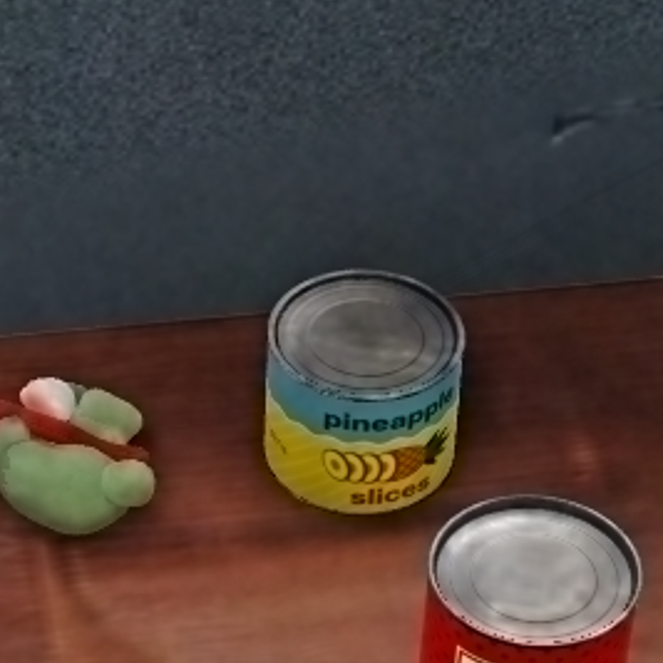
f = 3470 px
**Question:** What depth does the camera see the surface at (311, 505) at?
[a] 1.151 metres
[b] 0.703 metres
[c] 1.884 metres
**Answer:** a

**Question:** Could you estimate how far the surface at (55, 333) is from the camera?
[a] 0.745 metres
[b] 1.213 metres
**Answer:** b

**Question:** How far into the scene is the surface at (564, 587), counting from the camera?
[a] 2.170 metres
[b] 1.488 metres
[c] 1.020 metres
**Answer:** c

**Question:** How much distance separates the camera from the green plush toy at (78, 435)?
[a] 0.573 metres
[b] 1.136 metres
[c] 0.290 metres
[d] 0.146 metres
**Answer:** b

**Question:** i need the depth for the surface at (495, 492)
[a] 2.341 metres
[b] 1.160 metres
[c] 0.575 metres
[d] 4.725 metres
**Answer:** b

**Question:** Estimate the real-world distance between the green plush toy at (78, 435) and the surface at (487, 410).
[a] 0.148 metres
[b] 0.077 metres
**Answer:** a

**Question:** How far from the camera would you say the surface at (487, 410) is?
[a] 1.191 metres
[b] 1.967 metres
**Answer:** a

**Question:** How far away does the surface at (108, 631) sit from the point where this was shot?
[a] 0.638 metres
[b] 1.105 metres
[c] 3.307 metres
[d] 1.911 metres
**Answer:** b

